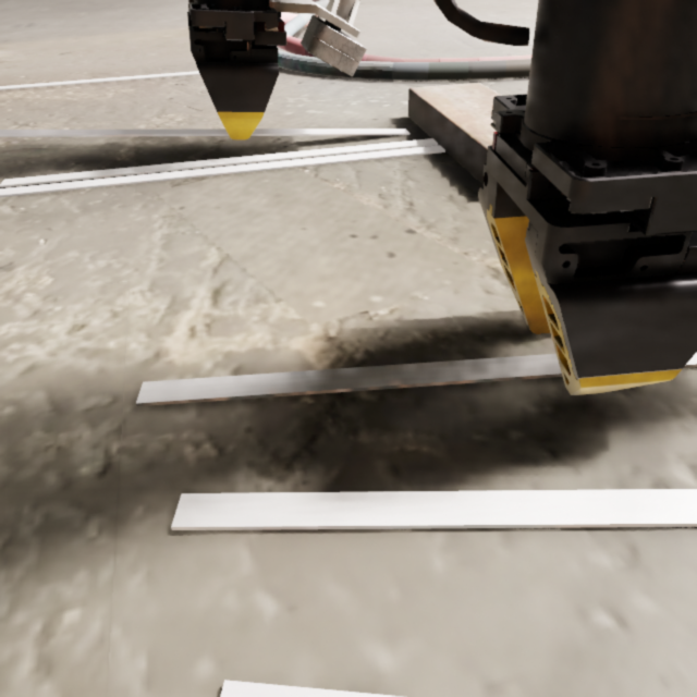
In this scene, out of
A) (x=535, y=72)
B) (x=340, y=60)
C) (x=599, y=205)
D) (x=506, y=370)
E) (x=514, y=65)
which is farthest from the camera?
(x=514, y=65)

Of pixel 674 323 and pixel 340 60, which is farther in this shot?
pixel 340 60

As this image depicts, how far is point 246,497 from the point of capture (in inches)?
8.03

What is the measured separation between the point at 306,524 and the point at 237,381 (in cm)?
8.1

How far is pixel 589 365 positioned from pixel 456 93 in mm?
417

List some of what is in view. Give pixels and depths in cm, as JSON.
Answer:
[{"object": "straight strip", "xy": [19, 132], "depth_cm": 47.0}, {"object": "flat strip", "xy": [524, 365], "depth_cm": 25.8}]

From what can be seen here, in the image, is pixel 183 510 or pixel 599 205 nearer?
pixel 599 205

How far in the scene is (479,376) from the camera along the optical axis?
253 millimetres

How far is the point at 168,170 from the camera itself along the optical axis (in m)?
0.477

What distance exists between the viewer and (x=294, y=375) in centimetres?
25.7

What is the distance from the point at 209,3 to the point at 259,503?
1.249 ft

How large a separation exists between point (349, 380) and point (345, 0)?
36.5cm

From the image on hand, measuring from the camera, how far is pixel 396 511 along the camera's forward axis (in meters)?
0.197

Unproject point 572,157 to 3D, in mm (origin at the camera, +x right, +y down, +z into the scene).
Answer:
(67, -57, 181)

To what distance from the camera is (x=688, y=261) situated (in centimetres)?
18.7

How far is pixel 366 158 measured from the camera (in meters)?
0.483

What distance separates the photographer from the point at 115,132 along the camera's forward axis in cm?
48.5

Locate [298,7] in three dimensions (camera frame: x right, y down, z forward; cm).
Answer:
(-3.6, -24.7, 43.9)
